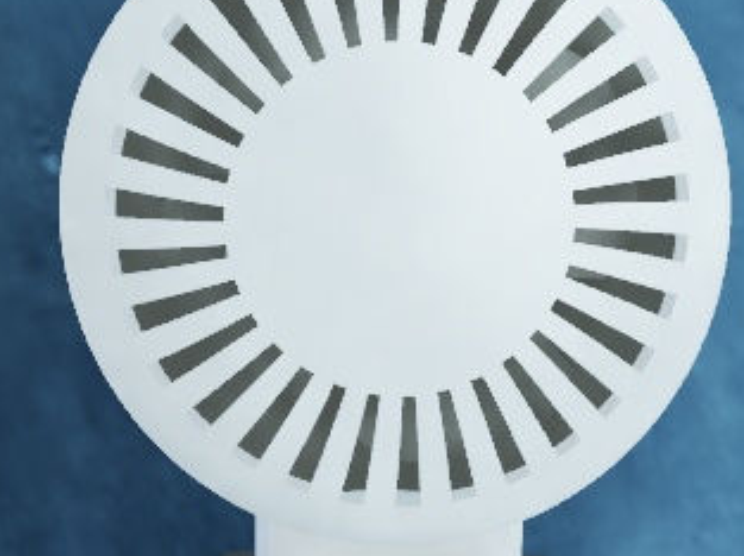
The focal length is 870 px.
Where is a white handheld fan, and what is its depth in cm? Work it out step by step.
Location: (381, 150)
Edge pixels: (150, 437), (729, 232)
Span in the image = √((729 - 150)² + (437 - 232)²) = 614 px
True span ≈ 8.4 cm
Distance = focal length · true span / span in the image = 870 · 8.4 / 614 = 11.9 cm
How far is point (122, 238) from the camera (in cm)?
11.5
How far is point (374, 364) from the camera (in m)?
0.116
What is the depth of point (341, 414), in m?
0.118
